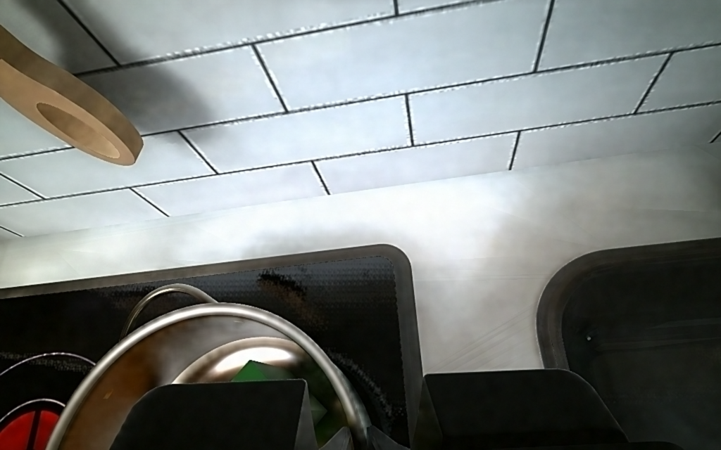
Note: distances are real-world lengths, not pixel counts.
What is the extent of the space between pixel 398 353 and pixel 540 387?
0.521 ft

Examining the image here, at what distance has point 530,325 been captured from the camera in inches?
7.95

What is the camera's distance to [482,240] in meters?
0.222

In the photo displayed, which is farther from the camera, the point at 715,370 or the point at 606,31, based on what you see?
the point at 715,370

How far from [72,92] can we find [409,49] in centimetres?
10.8

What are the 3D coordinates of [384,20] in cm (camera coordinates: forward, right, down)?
(14.3, 0.8, -6.7)

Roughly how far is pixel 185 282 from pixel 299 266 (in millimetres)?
65

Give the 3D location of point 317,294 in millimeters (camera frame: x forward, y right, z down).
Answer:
(223, -22, 35)

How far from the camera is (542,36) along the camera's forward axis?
15.3 cm

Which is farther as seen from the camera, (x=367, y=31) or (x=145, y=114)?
(x=145, y=114)

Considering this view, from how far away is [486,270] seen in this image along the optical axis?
0.708 feet

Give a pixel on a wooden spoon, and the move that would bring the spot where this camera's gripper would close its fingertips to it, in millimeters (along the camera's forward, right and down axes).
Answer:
(38,91), offset (-24, -94, -114)

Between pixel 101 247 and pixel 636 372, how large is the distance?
0.313 metres

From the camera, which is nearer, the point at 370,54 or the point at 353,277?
the point at 370,54

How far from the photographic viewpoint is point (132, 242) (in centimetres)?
26.1

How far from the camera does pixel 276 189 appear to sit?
9.47 inches

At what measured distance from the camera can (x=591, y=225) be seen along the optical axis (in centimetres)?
21.5

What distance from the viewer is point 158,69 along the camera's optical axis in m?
0.158
